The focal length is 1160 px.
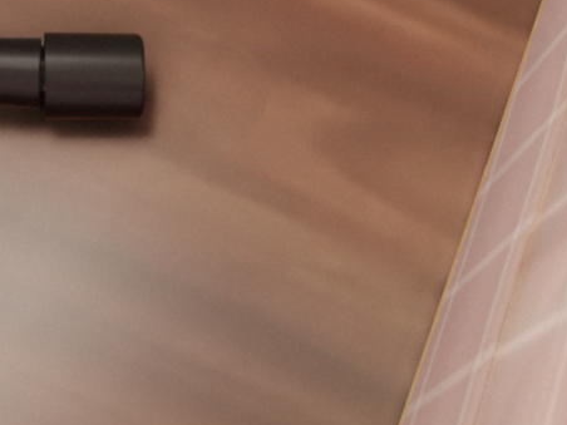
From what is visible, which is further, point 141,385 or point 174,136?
point 174,136

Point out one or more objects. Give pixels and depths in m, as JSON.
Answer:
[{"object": "hose connector", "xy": [102, 59], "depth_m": 0.288}]

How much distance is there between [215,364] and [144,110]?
2.80 inches

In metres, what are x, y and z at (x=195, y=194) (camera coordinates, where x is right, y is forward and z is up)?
(-0.023, 0.305, 0.005)

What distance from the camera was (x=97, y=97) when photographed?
290 millimetres

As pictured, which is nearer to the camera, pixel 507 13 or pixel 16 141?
pixel 16 141

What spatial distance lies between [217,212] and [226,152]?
0.018m

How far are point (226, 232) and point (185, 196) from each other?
0.048 feet

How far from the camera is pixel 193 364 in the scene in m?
0.290

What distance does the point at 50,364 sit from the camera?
0.283 metres

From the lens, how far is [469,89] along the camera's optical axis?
0.332 meters

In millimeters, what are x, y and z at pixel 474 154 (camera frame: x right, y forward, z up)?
(54, 325, 16)

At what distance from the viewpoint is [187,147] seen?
0.309 meters

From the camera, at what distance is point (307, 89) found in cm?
32.2

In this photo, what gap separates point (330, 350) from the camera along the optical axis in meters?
0.298

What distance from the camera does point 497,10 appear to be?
0.343m

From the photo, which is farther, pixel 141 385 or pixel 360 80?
pixel 360 80

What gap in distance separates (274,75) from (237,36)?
0.050 feet
